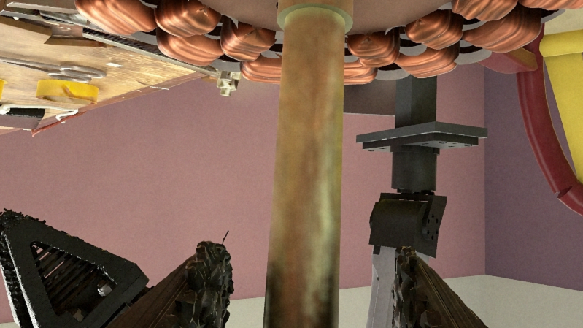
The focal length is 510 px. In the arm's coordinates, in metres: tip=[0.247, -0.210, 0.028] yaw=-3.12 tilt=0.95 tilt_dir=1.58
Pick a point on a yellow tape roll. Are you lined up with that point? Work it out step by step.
Yellow tape roll: at (63, 91)
Where the gripper would land if lowered vertically: (311, 254)
Error right in the image ~ -0.209 m
Error up in the image ~ -0.306 m (as if seen from straight overhead; perspective puts the point's pixel above the landing spot)
Image right, in the arm's axes = (cos(yaw), sin(yaw)) = (cos(-3.12), sin(-3.12)) = (-1.000, -0.022)
Image up, in the arm's axes = (-sin(yaw), cos(yaw)) = (0.022, -1.000)
Move = error right * image right + error up * image up = -0.209 * (-1.000, -0.022) + (-0.306) * (0.022, -1.000) = (0.202, 0.311) m
New position = tip + move = (0.247, -0.210) + (0.202, 0.311) = (0.449, 0.101) m
Length of the move = sqrt(0.202**2 + 0.311**2) = 0.371 m
Lined up (within 0.02 m)? 0.371 >= 0.02, so no
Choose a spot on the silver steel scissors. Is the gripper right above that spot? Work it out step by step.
Silver steel scissors: at (79, 75)
Where the gripper would land if lowered vertically: (311, 254)
Error right in the image ~ -0.177 m
Error up in the image ~ -0.261 m (as if seen from straight overhead; perspective puts the point's pixel above the landing spot)
Image right, in the arm's axes = (cos(yaw), sin(yaw)) = (cos(-3.12), sin(-3.12)) = (-1.000, -0.022)
Image up, in the arm's axes = (-sin(yaw), cos(yaw)) = (0.022, -1.000)
Move = error right * image right + error up * image up = -0.177 * (-1.000, -0.022) + (-0.261) * (0.022, -1.000) = (0.171, 0.265) m
New position = tip + move = (0.247, -0.210) + (0.171, 0.265) = (0.418, 0.055) m
Length of the move = sqrt(0.171**2 + 0.265**2) = 0.315 m
Lined up (within 0.02 m)? 0.315 >= 0.02, so no
